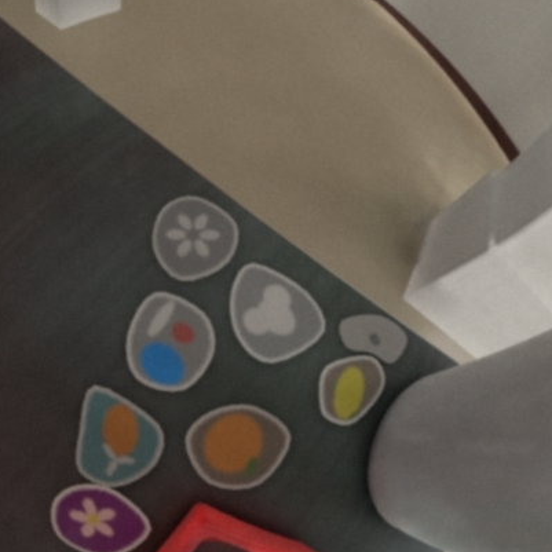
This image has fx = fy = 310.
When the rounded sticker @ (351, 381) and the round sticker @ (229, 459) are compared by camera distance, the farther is the rounded sticker.
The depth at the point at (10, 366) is 14.3cm.
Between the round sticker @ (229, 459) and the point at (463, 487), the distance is 13.2cm.
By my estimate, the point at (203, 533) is 10.6cm from the camera.
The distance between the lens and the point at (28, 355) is 15.0cm.
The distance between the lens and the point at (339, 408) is 20.3cm.
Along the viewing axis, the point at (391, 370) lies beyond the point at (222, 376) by 3.7cm.
